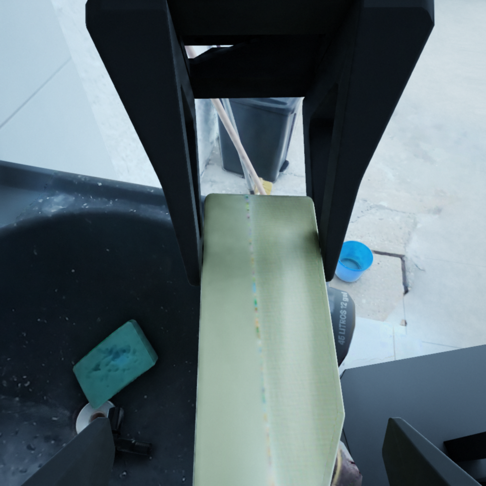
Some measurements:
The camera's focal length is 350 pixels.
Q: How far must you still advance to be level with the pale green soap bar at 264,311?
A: Roughly 1.5 cm.
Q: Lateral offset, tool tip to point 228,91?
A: Left 0.8 cm.
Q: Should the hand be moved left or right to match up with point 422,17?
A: Right.
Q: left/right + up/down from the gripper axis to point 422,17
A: Right 4.2 cm and up 10.1 cm.
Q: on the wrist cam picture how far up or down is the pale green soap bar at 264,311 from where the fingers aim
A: Up 2.9 cm.
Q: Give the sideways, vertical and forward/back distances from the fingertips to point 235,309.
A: Left 0.4 cm, up 2.9 cm and forward 1.6 cm.
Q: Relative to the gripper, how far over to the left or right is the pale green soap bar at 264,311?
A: Right 0.4 cm.
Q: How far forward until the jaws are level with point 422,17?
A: Roughly 3.1 cm.
